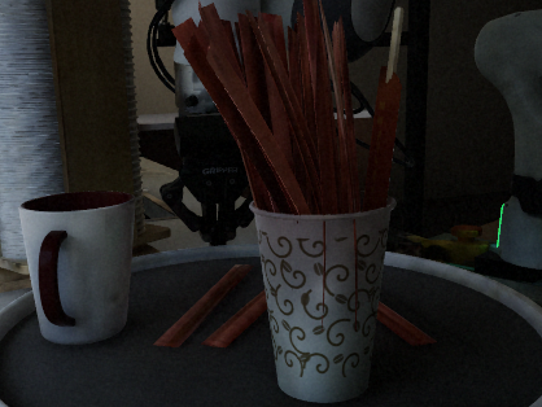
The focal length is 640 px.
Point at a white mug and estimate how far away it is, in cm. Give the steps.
Position in the image: (58, 240)
Endpoints: (30, 274), (132, 260)
Size in the image = sqrt((132 - 30)^2 + (274 - 260)^2) = 103 px
Physical size ≈ 7.8 cm
Distance from the camera = focal length * physical size / size in the image = 640 * 7.8 / 103 = 48.5 cm
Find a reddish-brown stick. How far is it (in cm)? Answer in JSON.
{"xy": [183, 325], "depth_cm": 51.8}
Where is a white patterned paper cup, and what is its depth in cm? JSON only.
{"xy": [322, 358], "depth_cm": 38.4}
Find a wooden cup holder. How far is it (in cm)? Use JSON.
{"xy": [94, 118], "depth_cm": 72.3}
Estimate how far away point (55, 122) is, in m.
0.702
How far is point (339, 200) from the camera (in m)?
0.412
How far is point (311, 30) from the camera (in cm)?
32.7
